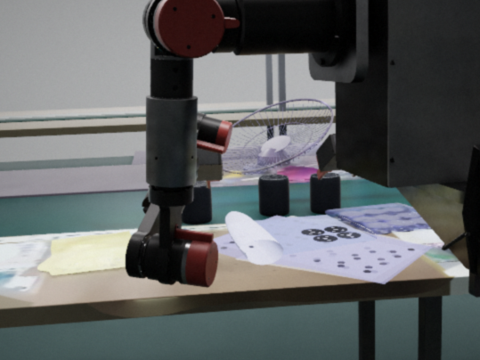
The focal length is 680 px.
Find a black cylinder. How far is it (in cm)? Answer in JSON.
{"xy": [272, 190], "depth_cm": 150.6}
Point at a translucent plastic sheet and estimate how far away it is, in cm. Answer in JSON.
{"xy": [380, 265], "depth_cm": 113.3}
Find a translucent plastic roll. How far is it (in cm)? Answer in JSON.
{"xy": [260, 252], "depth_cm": 122.2}
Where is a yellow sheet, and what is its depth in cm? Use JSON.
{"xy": [70, 251], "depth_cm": 126.9}
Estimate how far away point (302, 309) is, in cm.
294.6
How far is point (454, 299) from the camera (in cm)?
300.3
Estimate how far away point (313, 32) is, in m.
0.807
